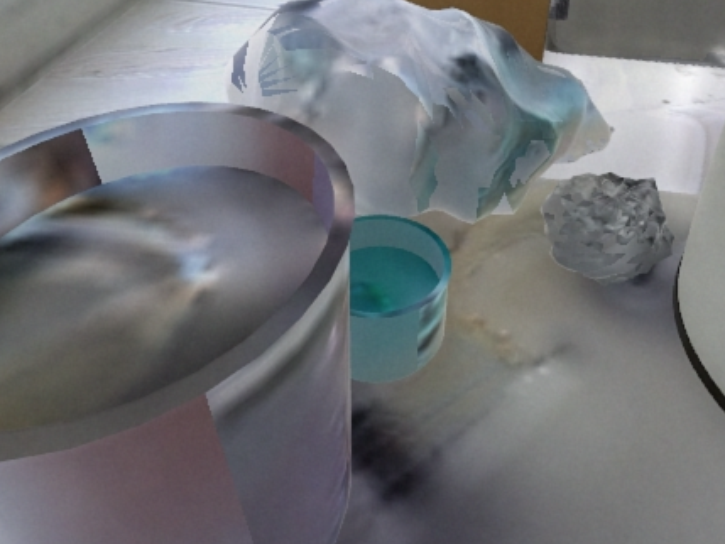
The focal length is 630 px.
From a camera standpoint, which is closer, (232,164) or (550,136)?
(232,164)

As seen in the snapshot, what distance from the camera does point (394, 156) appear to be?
0.17 metres

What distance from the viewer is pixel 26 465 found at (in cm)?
7.3

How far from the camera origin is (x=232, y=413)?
3.26 inches

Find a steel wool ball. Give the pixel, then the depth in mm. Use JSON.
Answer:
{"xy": [582, 220], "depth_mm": 209}

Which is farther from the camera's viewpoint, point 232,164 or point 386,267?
point 386,267

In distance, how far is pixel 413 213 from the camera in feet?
0.65

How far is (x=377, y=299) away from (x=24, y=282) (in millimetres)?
104

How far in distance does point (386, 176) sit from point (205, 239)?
75mm

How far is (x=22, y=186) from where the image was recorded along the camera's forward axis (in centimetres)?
11.5

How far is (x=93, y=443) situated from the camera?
7.1cm

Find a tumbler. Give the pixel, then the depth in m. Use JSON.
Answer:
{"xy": [4, 357], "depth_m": 0.096}

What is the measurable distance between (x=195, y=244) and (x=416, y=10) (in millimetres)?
109

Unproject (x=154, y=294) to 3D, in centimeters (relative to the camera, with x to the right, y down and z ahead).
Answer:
(-3.1, 0.3, 10.4)

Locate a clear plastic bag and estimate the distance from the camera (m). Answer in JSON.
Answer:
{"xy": [354, 78], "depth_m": 0.165}

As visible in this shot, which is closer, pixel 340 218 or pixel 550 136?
pixel 340 218

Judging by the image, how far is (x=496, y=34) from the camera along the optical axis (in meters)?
0.21

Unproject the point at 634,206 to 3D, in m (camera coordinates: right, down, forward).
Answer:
(0.094, -0.023, 0.206)

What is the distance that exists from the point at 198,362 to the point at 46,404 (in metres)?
0.02

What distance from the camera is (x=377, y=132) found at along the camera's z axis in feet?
0.57
